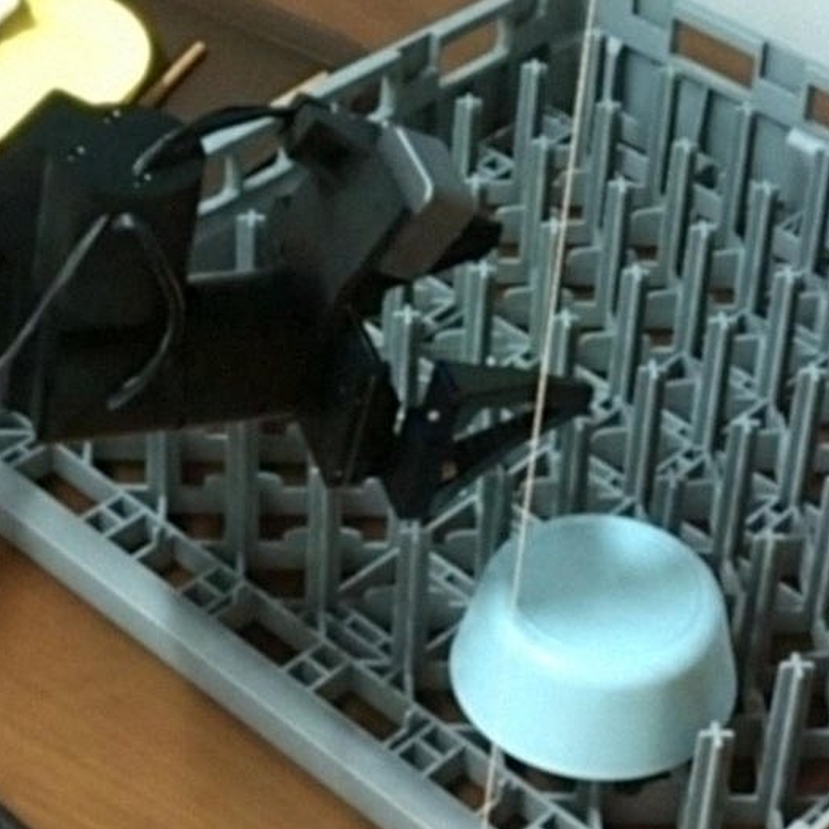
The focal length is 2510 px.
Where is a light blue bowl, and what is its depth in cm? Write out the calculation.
Pixel: (636, 700)
Endpoints: (452, 647), (730, 647)
Size in pixels = 730 - 452 = 278 px
Real size ≈ 11.4 cm
Distance from the camera = focal length × real size / size in pixels = 2510 × 11.4 / 278 = 102.9 cm
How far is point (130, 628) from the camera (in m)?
1.121
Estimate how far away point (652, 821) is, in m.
1.045
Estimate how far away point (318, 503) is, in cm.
108.9
